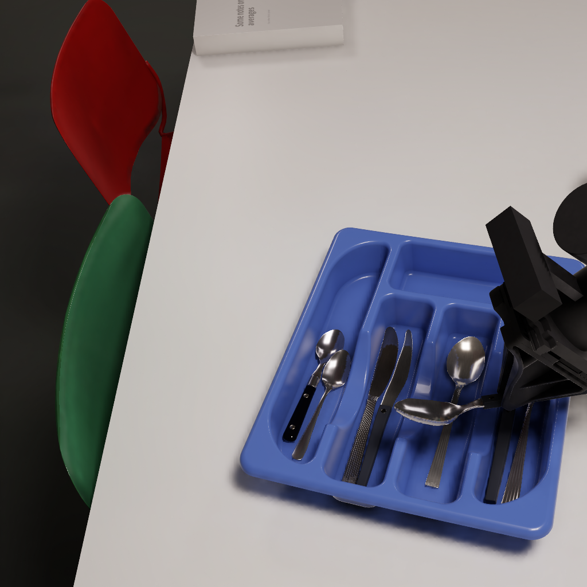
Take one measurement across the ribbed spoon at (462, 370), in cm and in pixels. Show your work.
Actual size ~ 3.6 cm
Endpoints: (447, 370), (482, 370)
Apparent size = 482 - 447 = 35 px
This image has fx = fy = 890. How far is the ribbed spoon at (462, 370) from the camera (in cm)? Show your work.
Depth = focal length * actual size / apparent size = 890 * 3.6 / 35 = 91.5 cm
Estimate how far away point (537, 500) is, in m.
0.759
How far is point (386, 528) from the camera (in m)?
0.808
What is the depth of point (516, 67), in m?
1.331
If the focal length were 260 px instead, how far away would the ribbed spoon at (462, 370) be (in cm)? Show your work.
Depth = focal length * actual size / apparent size = 260 * 3.6 / 35 = 26.7 cm
